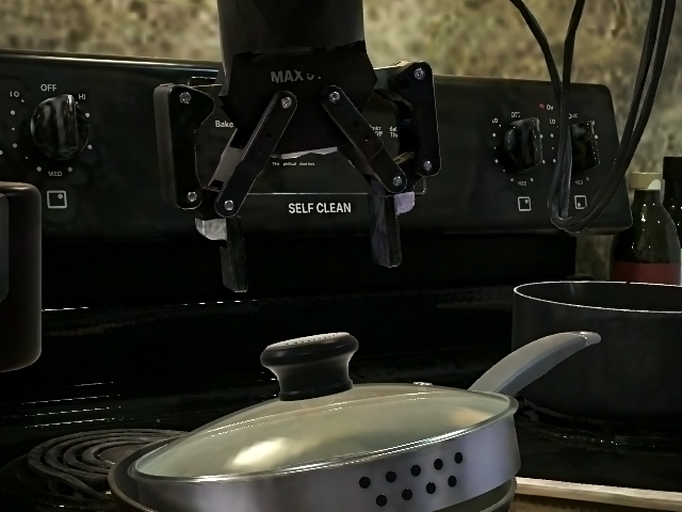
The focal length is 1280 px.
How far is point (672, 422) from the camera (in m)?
0.991
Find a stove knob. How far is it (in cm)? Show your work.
Position in the image: (526, 139)
Endpoints: (518, 120), (524, 172)
Apparent span = sqrt((524 - 518)^2 + (172 - 120)^2) = 52 px
Real span ≈ 5.0 cm
Depth = focal length * real span / apparent span = 1280 * 5.0 / 52 = 123.1 cm
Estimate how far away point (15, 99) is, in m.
0.972
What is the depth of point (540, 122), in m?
1.258
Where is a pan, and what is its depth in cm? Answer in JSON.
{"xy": [561, 344], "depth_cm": 83.1}
